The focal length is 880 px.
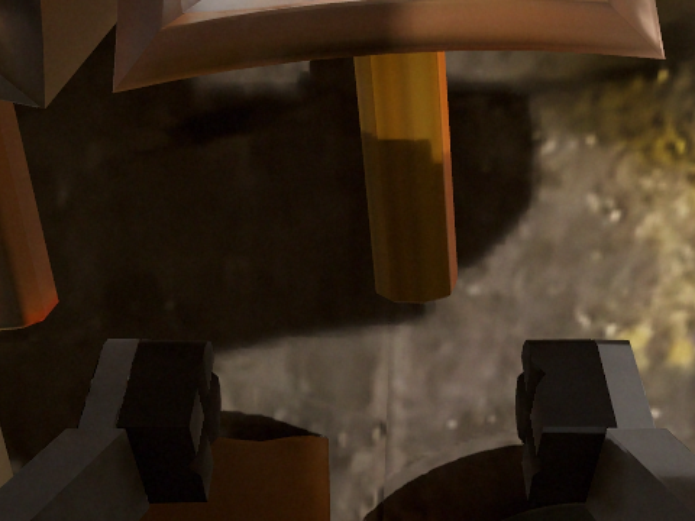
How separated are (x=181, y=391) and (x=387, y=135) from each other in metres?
0.106

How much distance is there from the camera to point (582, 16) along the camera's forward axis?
0.465ft

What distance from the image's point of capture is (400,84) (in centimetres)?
20.2

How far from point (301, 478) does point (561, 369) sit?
0.633 feet

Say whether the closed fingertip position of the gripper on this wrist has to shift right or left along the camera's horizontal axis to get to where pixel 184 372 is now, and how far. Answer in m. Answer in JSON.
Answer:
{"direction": "left", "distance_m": 0.025}

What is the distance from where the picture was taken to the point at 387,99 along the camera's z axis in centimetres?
20.4

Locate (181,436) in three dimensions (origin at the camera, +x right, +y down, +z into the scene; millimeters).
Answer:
(-21, 23, 115)

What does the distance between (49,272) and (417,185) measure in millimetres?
104

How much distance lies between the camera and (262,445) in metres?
0.314

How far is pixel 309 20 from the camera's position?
0.154 metres

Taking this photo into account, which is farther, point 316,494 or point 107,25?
point 316,494

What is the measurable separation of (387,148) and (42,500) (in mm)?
126

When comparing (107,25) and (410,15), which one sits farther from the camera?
(107,25)

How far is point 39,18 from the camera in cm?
15.6

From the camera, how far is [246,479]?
0.292m

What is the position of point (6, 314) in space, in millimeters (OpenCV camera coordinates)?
(-88, 14, 230)

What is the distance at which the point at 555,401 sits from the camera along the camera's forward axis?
0.115m

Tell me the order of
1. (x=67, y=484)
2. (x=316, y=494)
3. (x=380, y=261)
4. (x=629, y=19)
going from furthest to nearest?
1. (x=316, y=494)
2. (x=380, y=261)
3. (x=629, y=19)
4. (x=67, y=484)

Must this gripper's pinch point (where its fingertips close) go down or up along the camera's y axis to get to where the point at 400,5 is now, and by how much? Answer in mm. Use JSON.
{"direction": "up", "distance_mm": 60}

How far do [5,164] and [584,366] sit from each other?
6.27 inches

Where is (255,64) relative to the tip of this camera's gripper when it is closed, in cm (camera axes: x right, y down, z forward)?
(-1.9, -5.0, 2.3)

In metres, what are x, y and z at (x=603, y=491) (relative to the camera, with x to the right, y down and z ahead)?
(0.034, 0.031, 0.117)

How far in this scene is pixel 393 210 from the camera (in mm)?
215

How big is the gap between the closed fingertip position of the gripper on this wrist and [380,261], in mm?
93

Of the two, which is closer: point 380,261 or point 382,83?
point 382,83

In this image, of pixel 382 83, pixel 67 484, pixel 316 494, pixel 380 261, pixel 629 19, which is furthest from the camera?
pixel 316 494
